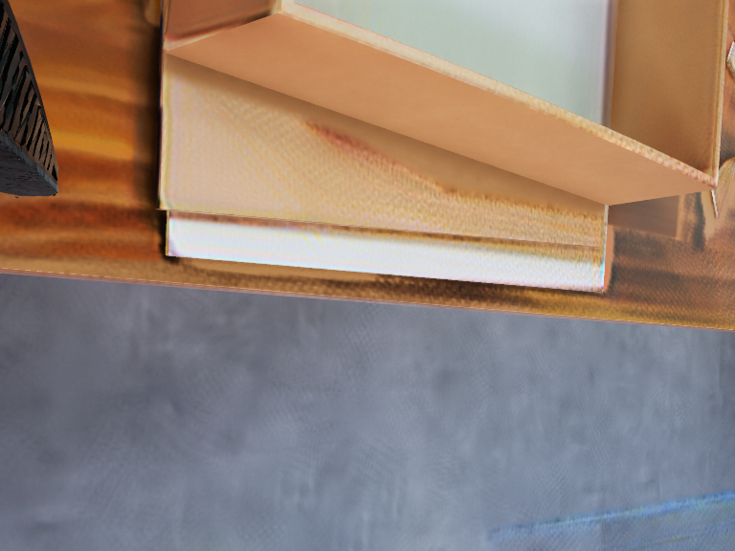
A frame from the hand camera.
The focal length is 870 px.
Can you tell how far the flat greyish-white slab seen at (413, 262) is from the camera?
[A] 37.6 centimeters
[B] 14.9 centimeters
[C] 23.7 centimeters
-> [A]
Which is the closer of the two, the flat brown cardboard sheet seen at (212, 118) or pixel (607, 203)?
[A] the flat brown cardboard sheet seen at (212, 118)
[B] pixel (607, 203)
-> [A]
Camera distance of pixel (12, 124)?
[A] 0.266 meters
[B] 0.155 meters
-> [B]
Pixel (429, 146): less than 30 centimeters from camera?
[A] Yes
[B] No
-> [B]
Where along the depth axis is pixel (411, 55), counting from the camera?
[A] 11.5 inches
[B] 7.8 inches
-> [A]
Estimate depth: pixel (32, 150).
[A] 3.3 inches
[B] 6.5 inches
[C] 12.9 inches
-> [B]
